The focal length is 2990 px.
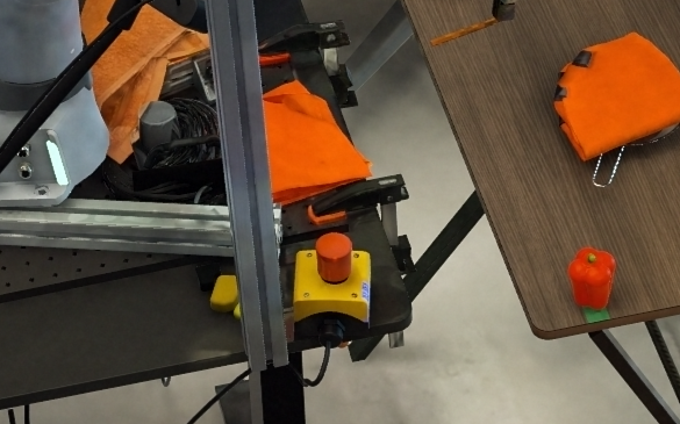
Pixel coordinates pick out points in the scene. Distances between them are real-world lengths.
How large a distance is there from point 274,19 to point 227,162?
0.615 m

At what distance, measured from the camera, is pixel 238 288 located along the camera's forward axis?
3.012 metres

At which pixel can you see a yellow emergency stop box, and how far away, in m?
(333, 300), 3.054 m

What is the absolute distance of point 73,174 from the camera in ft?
10.381

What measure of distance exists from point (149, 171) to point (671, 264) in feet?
1.865

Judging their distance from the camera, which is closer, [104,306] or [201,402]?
[104,306]

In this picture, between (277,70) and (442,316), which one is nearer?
(277,70)

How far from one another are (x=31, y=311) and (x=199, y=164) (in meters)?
0.236

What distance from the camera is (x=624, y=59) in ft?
11.103

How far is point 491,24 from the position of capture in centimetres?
334.5

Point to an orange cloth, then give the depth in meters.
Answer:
[645, 84], 3.350 meters

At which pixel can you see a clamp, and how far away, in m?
(385,186), 3.186 m

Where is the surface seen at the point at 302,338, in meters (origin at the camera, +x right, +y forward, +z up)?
(-0.038, 3.093, -0.131)

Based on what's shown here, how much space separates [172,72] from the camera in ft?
10.934

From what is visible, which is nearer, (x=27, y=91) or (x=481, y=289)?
(x=27, y=91)

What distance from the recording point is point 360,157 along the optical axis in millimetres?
3279

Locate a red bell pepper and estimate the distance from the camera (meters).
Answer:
(595, 273), 3.132 meters

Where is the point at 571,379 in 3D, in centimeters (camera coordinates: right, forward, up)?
(31.1, 403.2, -22.5)

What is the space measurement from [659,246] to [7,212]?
0.702 meters

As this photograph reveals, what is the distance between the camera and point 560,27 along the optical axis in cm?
349.9

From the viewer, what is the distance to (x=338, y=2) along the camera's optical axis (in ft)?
15.053
